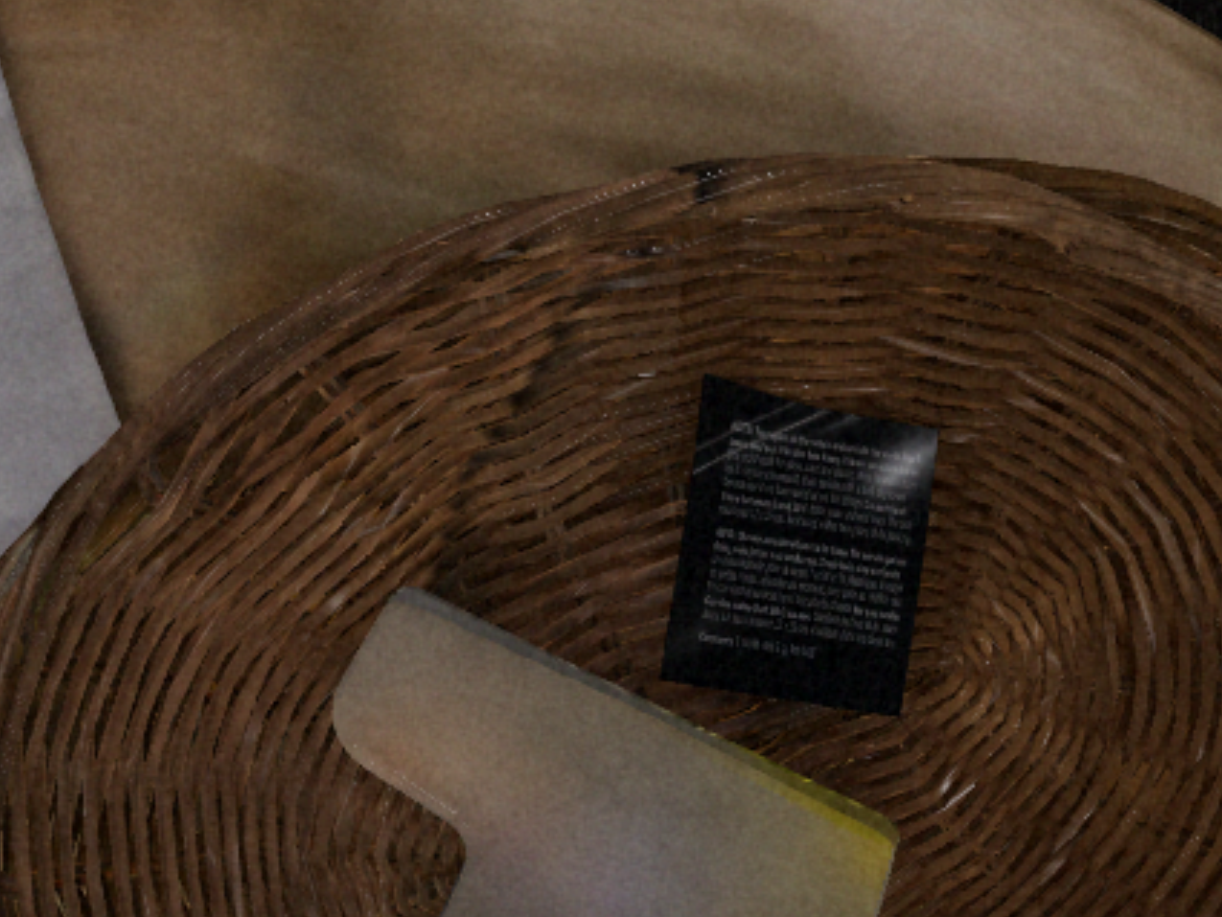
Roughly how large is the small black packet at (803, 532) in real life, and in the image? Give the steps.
Real span ≈ 4.6 cm
Edge pixels: (779, 698), (822, 408)
Span in pixels = √((822 - 779)² + (698 - 408)²) = 293 px
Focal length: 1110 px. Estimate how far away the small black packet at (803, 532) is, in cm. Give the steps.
Depth = focal length × real span / span in pixels = 1110 × 4.6 / 293 = 17.4 cm
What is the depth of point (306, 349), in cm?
13.1
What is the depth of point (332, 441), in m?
0.147
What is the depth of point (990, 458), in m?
0.178
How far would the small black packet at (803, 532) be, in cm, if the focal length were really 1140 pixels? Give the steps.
Depth = focal length × real span / span in pixels = 1140 × 4.6 / 293 = 17.9 cm
